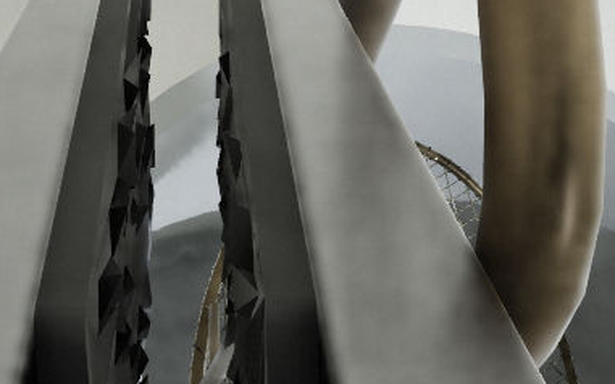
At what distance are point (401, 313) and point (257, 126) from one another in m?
0.019

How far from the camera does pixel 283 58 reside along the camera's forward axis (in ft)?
0.213

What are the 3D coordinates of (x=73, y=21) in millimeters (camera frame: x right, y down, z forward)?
(-14, -11, 70)

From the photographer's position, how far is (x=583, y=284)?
4.7 cm

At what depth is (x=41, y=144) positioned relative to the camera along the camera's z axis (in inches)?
2.15

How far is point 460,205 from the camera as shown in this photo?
0.598 metres

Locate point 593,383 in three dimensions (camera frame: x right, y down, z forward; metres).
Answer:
(0.144, 0.097, 0.605)

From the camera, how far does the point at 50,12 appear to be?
0.072 metres

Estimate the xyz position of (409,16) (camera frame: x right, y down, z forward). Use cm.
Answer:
(6.9, -12.0, 80.1)

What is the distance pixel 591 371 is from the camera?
60.4cm

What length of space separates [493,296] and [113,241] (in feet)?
0.061

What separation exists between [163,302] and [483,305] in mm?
662

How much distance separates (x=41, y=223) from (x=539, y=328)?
0.82 inches

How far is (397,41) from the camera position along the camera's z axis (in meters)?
0.456

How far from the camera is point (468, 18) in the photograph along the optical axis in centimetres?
81.5

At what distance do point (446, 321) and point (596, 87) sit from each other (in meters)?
0.010

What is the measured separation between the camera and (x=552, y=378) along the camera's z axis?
25.15 inches
